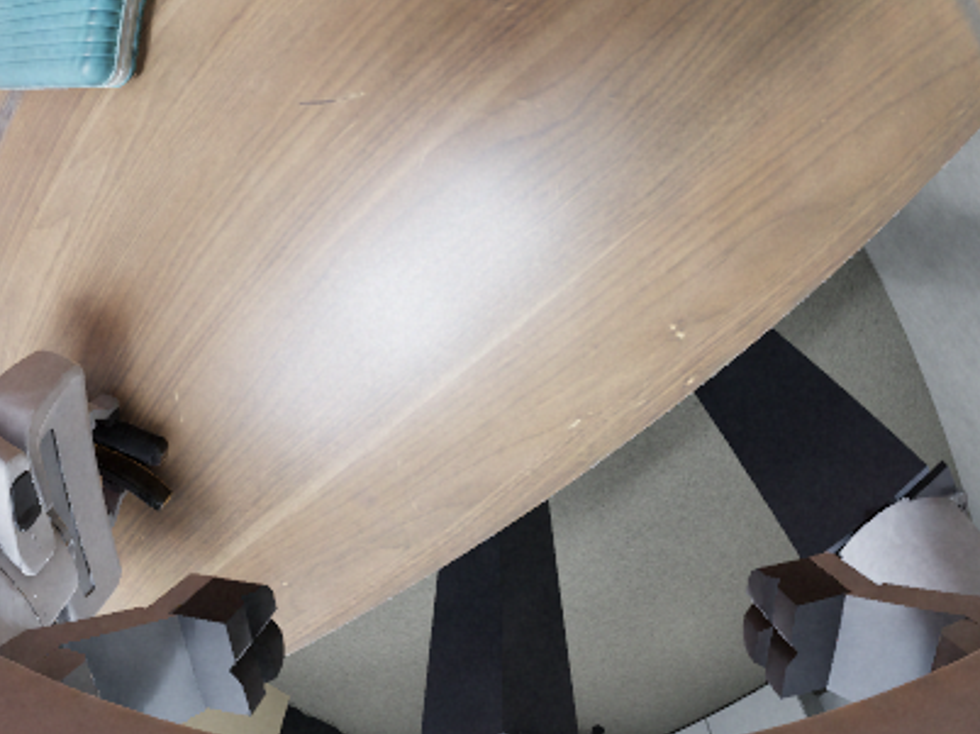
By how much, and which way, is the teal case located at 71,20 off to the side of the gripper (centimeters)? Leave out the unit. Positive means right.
-24.1

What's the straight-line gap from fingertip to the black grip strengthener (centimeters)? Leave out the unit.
34.8

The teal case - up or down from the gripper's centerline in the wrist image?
up

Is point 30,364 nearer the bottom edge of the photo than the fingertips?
no

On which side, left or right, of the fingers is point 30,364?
left

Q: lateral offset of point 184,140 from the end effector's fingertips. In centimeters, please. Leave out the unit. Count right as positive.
-19.3

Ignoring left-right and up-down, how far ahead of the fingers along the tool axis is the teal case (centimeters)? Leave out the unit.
12.2

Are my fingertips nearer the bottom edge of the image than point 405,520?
yes

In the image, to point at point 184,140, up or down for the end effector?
up

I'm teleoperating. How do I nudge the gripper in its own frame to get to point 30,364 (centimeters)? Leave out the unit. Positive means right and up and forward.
[-28.5, 2.1, 16.0]

